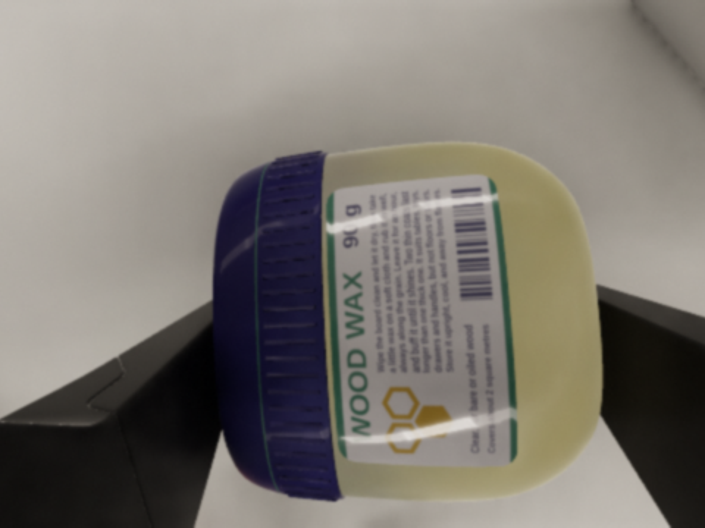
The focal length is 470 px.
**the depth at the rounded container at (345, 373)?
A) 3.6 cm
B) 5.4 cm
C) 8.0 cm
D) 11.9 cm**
C

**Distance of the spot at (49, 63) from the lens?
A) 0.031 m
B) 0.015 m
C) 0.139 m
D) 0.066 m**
C

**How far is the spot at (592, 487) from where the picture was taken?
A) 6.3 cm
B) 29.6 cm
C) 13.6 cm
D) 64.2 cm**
C

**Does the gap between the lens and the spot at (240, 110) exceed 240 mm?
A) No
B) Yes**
A

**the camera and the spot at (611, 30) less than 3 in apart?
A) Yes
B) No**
B

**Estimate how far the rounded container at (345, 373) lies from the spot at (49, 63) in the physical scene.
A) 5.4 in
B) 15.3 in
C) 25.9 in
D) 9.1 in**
A

